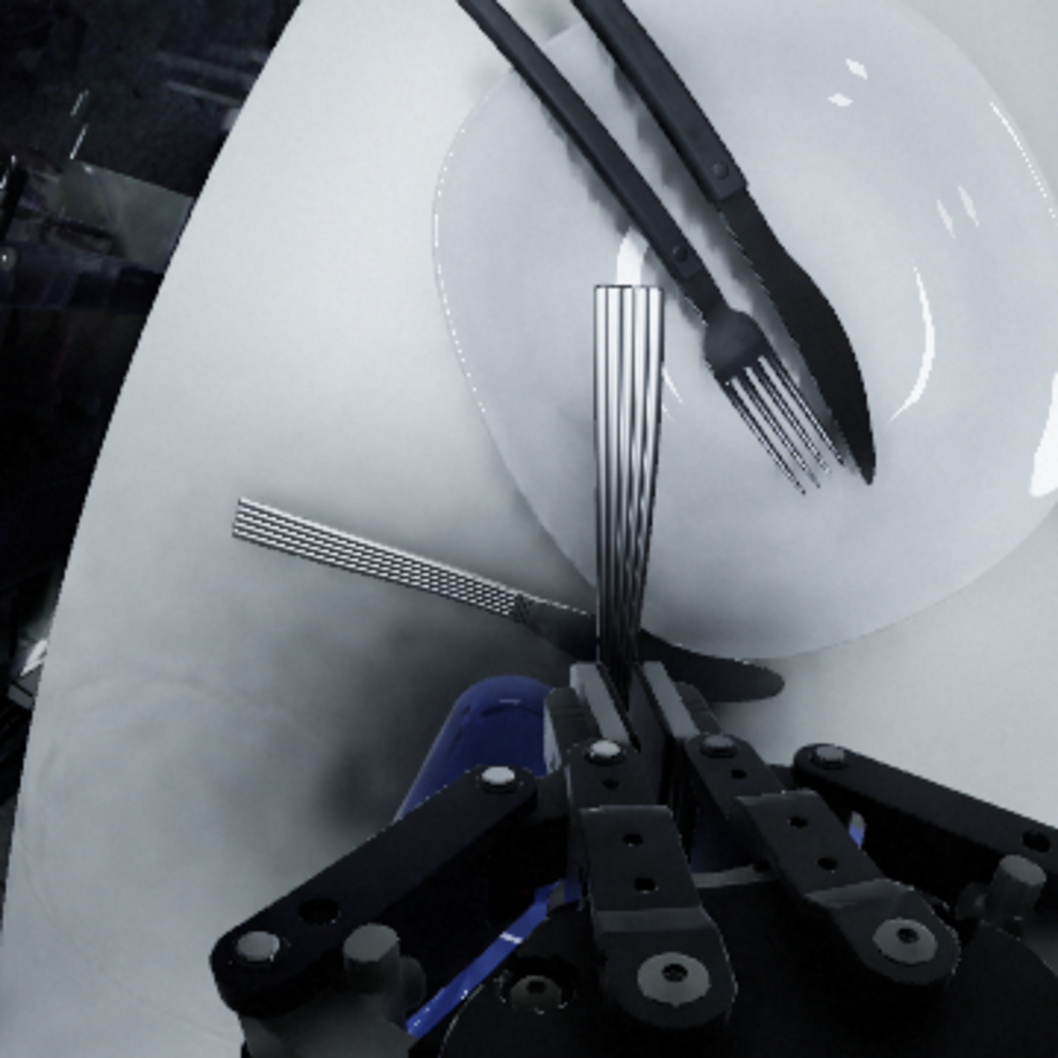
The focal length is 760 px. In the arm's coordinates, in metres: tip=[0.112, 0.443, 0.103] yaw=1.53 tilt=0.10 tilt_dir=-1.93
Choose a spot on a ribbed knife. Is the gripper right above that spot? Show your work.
Ribbed knife: pixel (583, 636)
Going straight down, the gripper lands at: (587, 581)
Offset right in the picture ~ -0.001 m
Offset up in the picture ~ -0.019 m
Picture right, in the arm's axes = (cos(yaw), sin(yaw)) = (cos(1.53), sin(1.53)) = (0.041, 0.999)
Picture up, in the arm's axes = (-sin(yaw), cos(yaw)) = (-0.999, 0.041)
Move = offset right * picture right + offset up * picture up = -0.001 * (0.041, 0.999) + (-0.019) * (-0.999, 0.041) = (0.019, -0.002) m
New position = tip + move = (0.112, 0.443) + (0.019, -0.002) = (0.131, 0.441) m
Distance to move = sqrt(0.019**2 + (-0.002)**2) = 0.019 m
Lined up (within 0.02 m)? 0.019 < 0.02, so yes
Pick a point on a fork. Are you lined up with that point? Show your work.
Fork: pixel (727, 357)
Going straight down, the gripper lands at: (587, 581)
Offset right in the picture ~ 0.046 m
Offset up in the picture ~ 0.078 m
Picture right, in the arm's axes = (cos(yaw), sin(yaw)) = (cos(1.53), sin(1.53)) = (0.041, 0.999)
Picture up, in the arm's axes = (-sin(yaw), cos(yaw)) = (-0.999, 0.041)
Move = offset right * picture right + offset up * picture up = 0.046 * (0.041, 0.999) + 0.078 * (-0.999, 0.041) = (-0.076, 0.049) m
New position = tip + move = (0.112, 0.443) + (-0.076, 0.049) = (0.036, 0.492) m
Distance to move = sqrt((-0.076)**2 + 0.049**2) = 0.090 m
Lined up (within 0.02 m)? 0.090 >= 0.02, so no
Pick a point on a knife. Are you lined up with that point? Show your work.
Knife: pixel (662, 95)
Going straight down, the gripper lands at: (587, 581)
Offset right in the picture ~ 0.022 m
Offset up in the picture ~ 0.155 m
Picture right, in the arm's axes = (cos(yaw), sin(yaw)) = (cos(1.53), sin(1.53)) = (0.041, 0.999)
Picture up, in the arm's axes = (-sin(yaw), cos(yaw)) = (-0.999, 0.041)
Move = offset right * picture right + offset up * picture up = 0.022 * (0.041, 0.999) + 0.155 * (-0.999, 0.041) = (-0.154, 0.028) m
New position = tip + move = (0.112, 0.443) + (-0.154, 0.028) = (-0.042, 0.471) m
Distance to move = sqrt((-0.154)**2 + 0.028**2) = 0.157 m
Lined up (within 0.02 m)? 0.157 >= 0.02, so no
